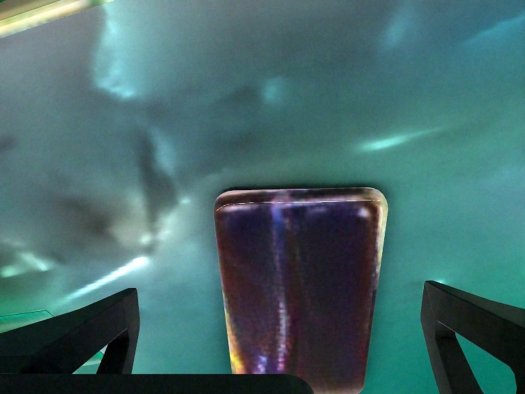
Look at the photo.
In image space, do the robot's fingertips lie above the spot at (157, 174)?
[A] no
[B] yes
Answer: [A] no
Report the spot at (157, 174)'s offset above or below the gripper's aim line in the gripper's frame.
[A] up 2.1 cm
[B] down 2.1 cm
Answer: [A] up 2.1 cm
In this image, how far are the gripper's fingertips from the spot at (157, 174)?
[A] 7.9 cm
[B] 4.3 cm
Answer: [A] 7.9 cm
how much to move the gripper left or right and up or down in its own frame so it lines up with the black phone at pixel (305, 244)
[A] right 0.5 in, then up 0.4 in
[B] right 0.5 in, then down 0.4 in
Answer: [B] right 0.5 in, then down 0.4 in
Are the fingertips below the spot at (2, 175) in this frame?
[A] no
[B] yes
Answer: [B] yes
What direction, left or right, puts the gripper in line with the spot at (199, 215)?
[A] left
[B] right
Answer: [A] left
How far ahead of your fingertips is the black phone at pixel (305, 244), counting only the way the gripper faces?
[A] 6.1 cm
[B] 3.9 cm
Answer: [A] 6.1 cm
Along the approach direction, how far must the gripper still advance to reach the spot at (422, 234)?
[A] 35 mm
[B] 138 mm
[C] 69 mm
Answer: [C] 69 mm
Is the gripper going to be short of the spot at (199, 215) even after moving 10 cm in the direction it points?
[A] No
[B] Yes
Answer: [A] No
